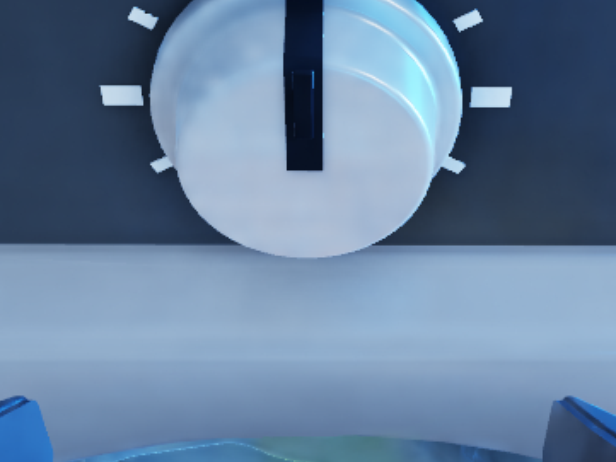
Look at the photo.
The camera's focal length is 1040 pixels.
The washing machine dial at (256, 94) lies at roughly 0.149 m from the camera.
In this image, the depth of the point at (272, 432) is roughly 0.212 m.
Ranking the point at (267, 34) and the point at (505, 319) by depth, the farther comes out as the point at (505, 319).
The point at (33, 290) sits 0.199 m from the camera.
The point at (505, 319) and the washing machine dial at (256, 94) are 0.073 m apart.
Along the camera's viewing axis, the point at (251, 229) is 0.167 m out.
